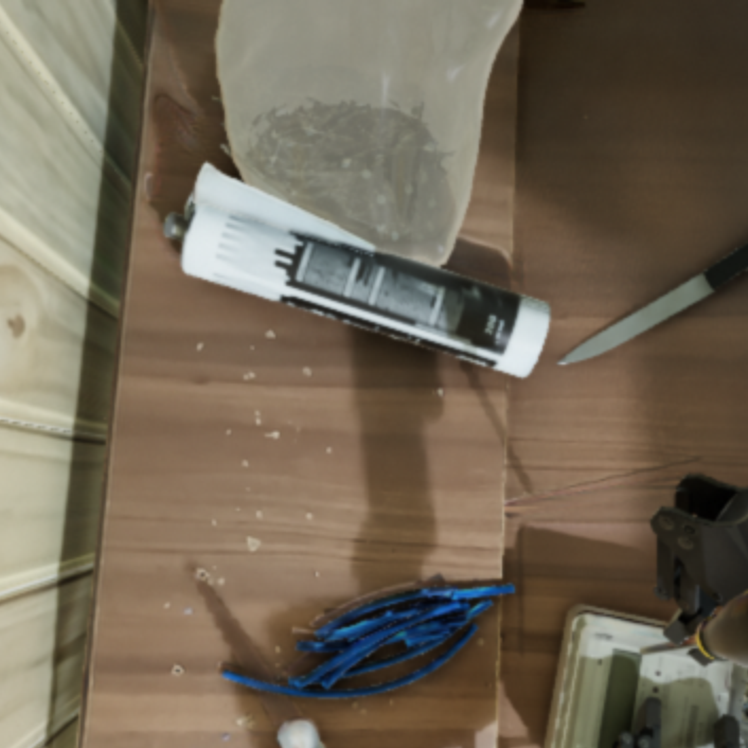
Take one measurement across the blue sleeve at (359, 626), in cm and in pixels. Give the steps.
True size ≈ 6.3 cm
Endpoints: (324, 638), (421, 606)
Size in pixels = √((421 - 324)² + (638 - 606)²) = 102 px
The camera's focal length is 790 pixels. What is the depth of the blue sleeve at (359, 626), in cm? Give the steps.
Depth = focal length · true size / size in pixels = 790 · 6.3 / 102 = 48.8 cm
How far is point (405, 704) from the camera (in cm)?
50.0
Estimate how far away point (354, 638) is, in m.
0.50
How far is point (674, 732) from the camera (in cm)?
46.6
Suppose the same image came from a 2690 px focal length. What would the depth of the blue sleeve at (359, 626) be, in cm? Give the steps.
Depth = focal length · true size / size in pixels = 2690 · 6.3 / 102 = 166.1 cm
